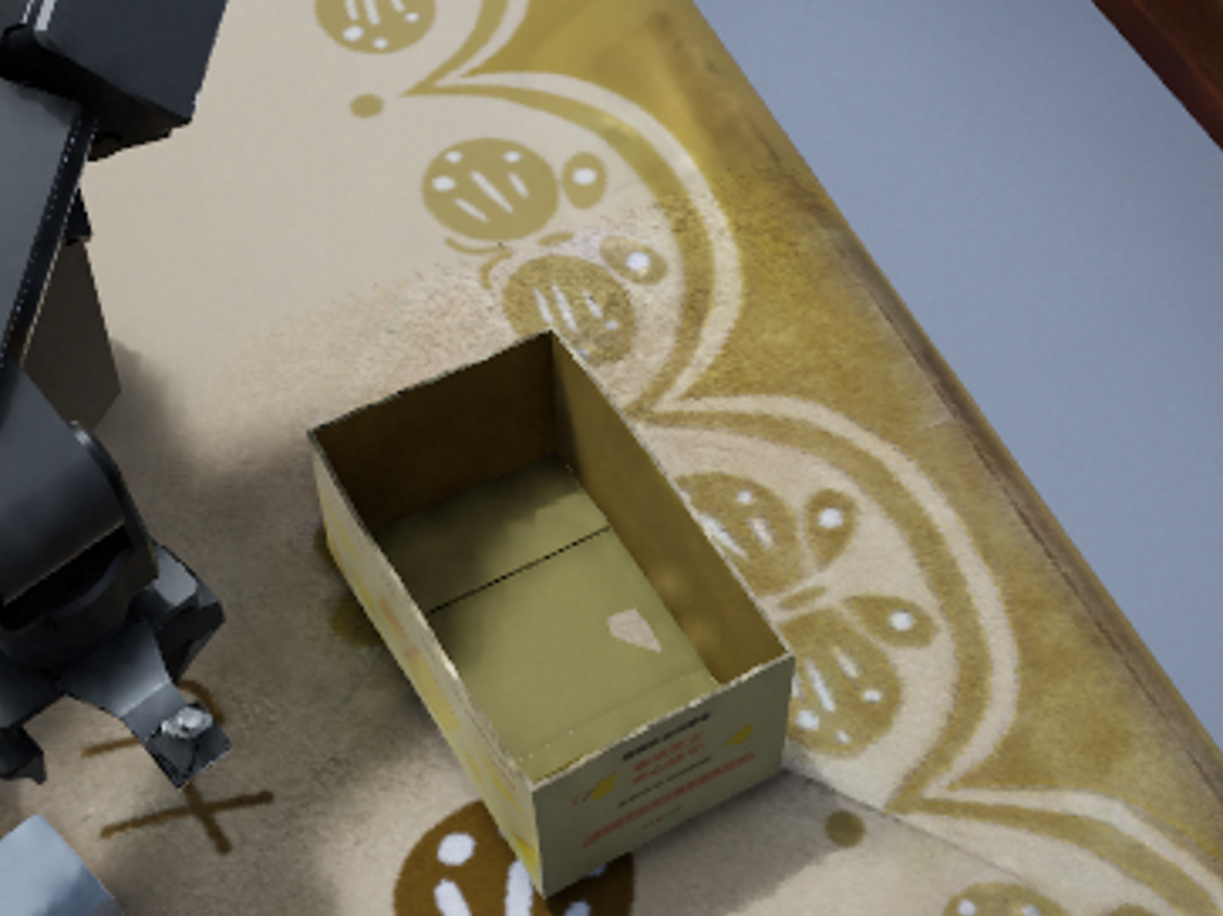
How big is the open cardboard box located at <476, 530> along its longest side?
about 0.27 meters
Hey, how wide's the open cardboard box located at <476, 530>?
about 0.17 meters
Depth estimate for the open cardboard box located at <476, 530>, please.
about 1.26 meters
